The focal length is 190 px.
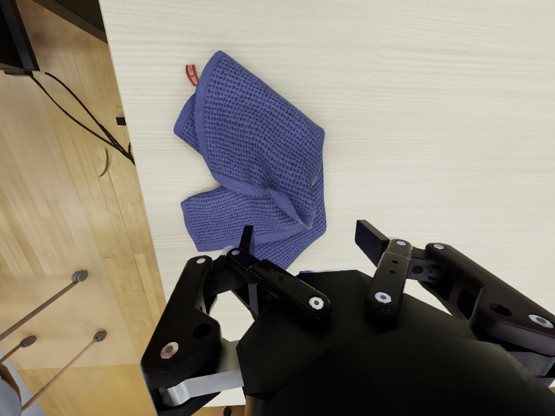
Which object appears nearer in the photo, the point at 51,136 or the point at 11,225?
the point at 51,136

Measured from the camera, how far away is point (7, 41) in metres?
0.614

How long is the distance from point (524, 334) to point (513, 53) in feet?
1.049

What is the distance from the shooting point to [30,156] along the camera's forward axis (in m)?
0.875

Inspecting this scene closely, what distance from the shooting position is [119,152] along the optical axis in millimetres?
884

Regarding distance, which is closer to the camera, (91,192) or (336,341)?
(336,341)

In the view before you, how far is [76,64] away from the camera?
0.759m

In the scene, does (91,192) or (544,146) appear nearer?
(544,146)

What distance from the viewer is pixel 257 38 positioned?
0.637 feet

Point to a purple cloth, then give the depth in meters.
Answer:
(257,180), 0.187 meters

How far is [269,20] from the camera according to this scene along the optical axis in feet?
0.621

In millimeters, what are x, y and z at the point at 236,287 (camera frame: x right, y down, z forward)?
(-24, 47, 113)

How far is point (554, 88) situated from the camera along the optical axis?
0.734 feet

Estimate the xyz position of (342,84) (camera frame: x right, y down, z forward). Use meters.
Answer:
(0.075, -0.141, 0.212)

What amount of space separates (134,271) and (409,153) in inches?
55.36

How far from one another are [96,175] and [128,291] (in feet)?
2.345

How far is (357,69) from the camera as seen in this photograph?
208mm

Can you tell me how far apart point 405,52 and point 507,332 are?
0.263 m
